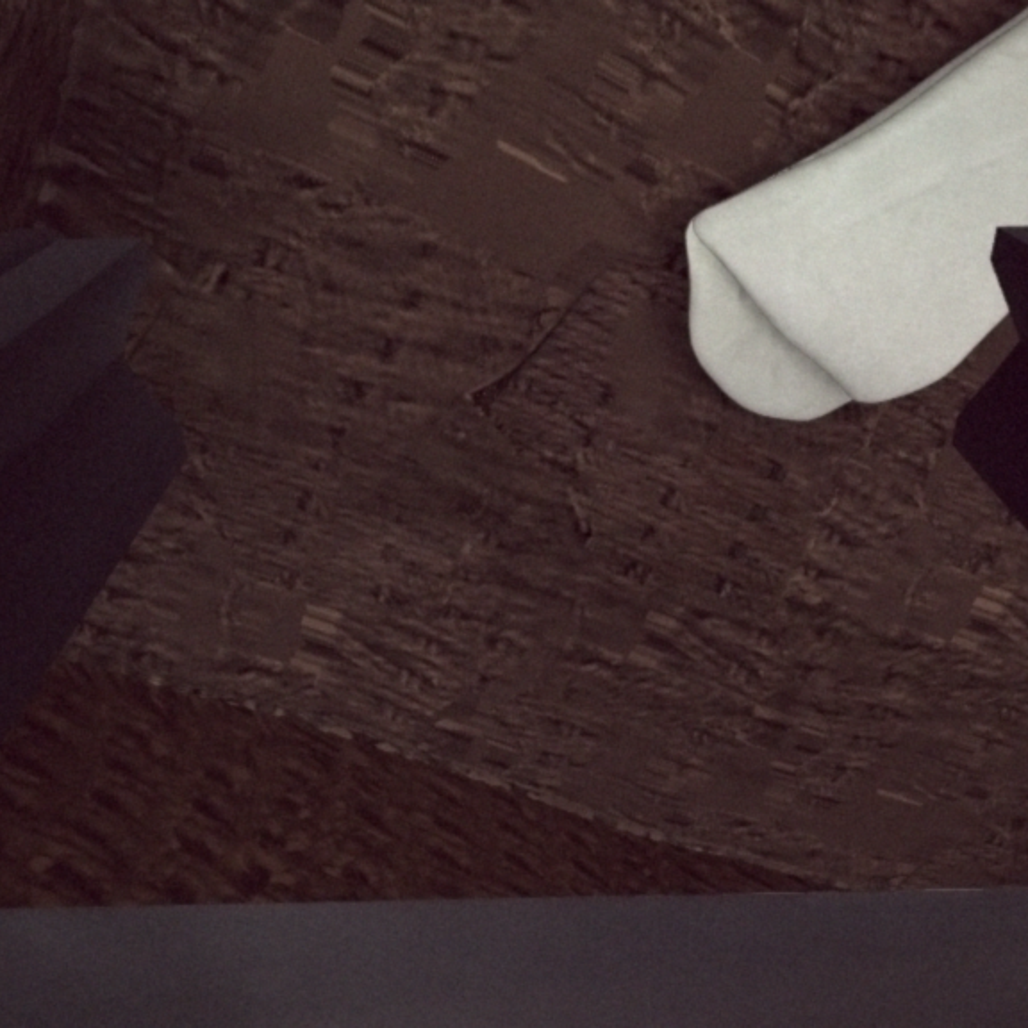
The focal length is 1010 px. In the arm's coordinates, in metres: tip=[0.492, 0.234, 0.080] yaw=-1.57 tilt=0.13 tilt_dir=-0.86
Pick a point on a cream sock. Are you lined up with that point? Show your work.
Cream sock: pixel (877, 306)
Where the gripper would land: (488, 178)
Offset right in the image ≈ 0.084 m
Offset up in the image ≈ -0.027 m
Image right, in the arm's axes = (cos(yaw), sin(yaw)) = (cos(-1.57), sin(-1.57)) = (0.001, -1.000)
Image up, in the arm's axes = (-sin(yaw), cos(yaw)) = (1.000, 0.001)
Move = offset right * image right + offset up * image up = 0.084 * (0.001, -1.000) + (-0.027) * (1.000, 0.001) = (-0.027, -0.084) m
Target = tip + move = (0.492, 0.234) + (-0.027, -0.084) = (0.465, 0.150) m
Length of the move = sqrt((-0.027)^2 + (-0.084)^2) = 0.088 m
Lined up (within 0.02 m)? 0.088 >= 0.02, so no
